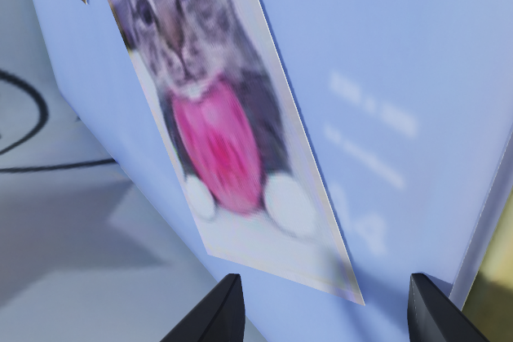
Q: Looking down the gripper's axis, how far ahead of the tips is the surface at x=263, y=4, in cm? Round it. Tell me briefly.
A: About 4cm, forward only.
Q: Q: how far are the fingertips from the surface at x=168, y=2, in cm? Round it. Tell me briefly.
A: It measures 11cm.
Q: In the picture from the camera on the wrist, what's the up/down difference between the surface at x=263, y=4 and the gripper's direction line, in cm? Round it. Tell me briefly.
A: Approximately 6cm up.
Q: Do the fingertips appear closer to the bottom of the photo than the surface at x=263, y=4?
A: Yes.
